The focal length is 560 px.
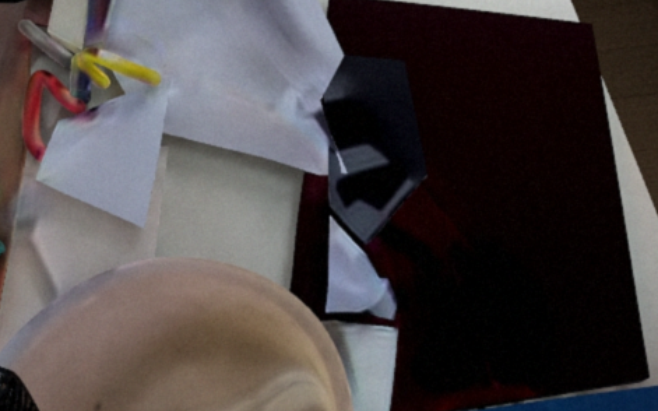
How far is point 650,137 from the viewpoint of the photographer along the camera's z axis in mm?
1280

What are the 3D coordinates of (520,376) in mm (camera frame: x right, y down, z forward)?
(112, 101, 330)

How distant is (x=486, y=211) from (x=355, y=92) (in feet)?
0.438

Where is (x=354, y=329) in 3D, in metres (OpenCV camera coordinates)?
(0.015, 0.077, 0.346)

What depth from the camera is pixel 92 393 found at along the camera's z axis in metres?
0.309

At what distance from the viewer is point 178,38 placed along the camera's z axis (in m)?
0.480

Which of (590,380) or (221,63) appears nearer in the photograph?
(590,380)

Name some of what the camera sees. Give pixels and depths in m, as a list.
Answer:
- pale white scrap (375,299): 0.339 m
- bent yellow pipe cleaner (85,56): 0.457 m
- white paper (122,143): 0.426 m
- bent red pipe cleaner (73,106): 0.446 m

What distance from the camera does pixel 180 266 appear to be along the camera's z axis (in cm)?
26.6

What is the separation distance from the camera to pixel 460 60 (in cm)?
45.0

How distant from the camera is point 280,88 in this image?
1.390 feet

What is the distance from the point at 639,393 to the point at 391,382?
0.139 m

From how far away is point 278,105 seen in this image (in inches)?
16.33

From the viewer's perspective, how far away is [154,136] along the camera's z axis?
42.7 centimetres

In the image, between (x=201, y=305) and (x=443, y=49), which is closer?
(x=201, y=305)

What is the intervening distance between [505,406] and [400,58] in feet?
0.897

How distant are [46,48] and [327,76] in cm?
25.6

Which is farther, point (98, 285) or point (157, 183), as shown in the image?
point (157, 183)
